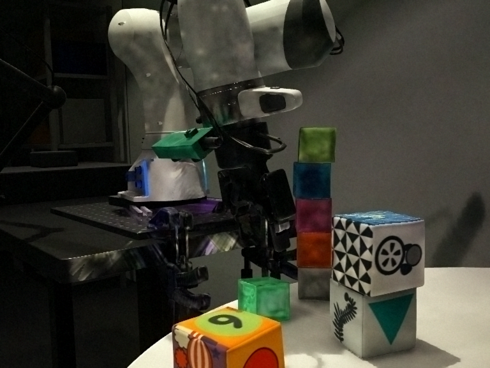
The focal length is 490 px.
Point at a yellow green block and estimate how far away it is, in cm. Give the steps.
Pixel: (309, 145)
Endpoints: (298, 145), (335, 145)
Size in pixels = 335 - 298 = 37 px
Real size ≈ 5.5 cm
Depth = focal length × real size / size in pixels = 490 × 5.5 / 37 = 72.8 cm
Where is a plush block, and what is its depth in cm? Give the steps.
Pixel: (374, 260)
Endpoints: (331, 253), (424, 253)
Size in pixels = 424 - 331 = 93 px
Real size ≈ 10.4 cm
Depth = focal length × real size / size in pixels = 490 × 10.4 / 93 = 54.8 cm
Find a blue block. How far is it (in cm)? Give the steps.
Pixel: (308, 177)
Endpoints: (311, 198), (312, 162)
Size in pixels = √((312 - 311)² + (198 - 162)²) = 36 px
Real size ≈ 5.3 cm
Depth = focal length × real size / size in pixels = 490 × 5.3 / 36 = 72.1 cm
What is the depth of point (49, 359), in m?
2.244
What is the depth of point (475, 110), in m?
1.477
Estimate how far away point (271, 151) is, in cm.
54.7
